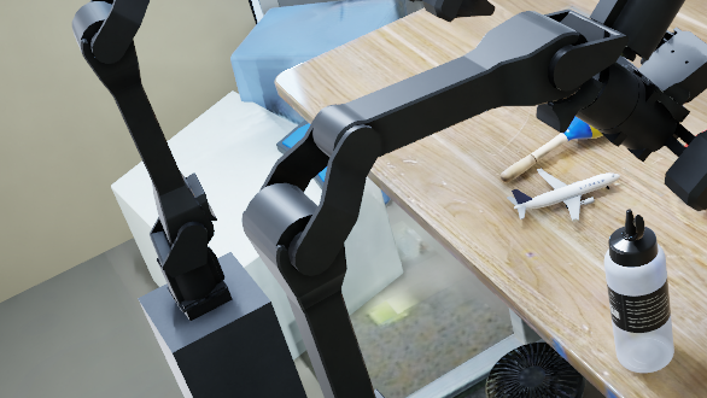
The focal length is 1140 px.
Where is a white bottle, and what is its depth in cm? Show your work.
Pixel: (646, 323)
Edges: (610, 313), (670, 306)
Apparent size = √((670 − 610)² + (313 − 306)²) = 60 px
Actual size ≈ 6.1 cm
Depth = focal length × actual size ÷ apparent size = 1140 × 6.1 ÷ 60 = 115.9 cm
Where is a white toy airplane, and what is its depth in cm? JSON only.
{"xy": [573, 194], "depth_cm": 145.8}
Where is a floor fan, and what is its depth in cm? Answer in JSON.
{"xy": [524, 375], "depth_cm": 235.4}
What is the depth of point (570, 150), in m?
1.563
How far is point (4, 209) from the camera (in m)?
3.013
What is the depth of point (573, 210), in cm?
143.5
